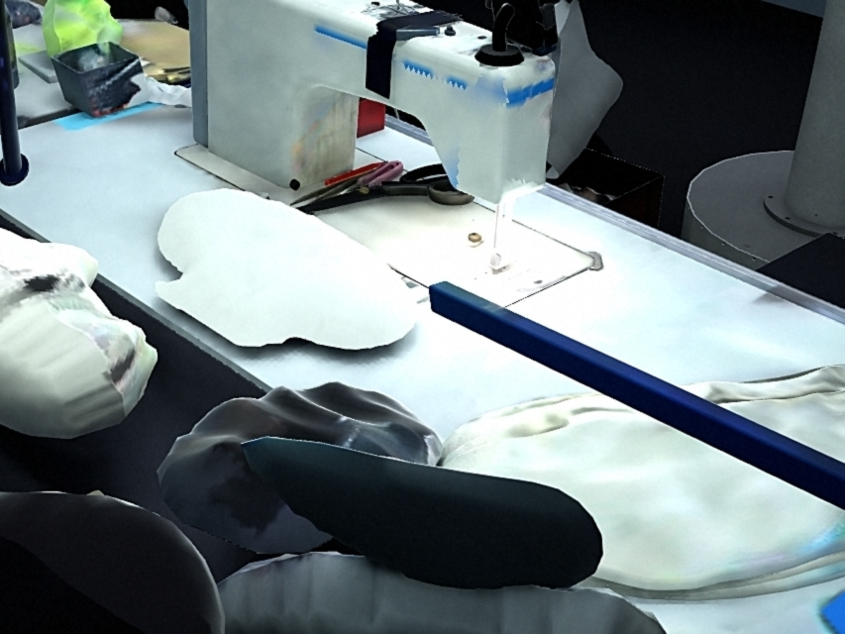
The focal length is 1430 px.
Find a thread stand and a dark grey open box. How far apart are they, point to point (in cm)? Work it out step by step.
Thread stand: pixel (14, 172), depth ≈ 164.4 cm
Dark grey open box: pixel (107, 71), depth ≈ 180.1 cm
Gap across the image ≈ 16.5 cm
Depth gap = 180.1 − 164.4 = 15.7 cm
Distance = √(gap across the image² + depth gap²) = √(16.5² + 15.7²) = 22.8 cm
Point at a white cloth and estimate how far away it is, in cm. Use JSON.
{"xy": [339, 292], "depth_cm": 133.5}
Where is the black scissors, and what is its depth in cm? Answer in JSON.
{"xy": [451, 195], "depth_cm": 158.7}
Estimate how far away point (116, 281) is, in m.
1.436
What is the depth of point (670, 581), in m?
1.028
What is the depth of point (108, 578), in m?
0.772
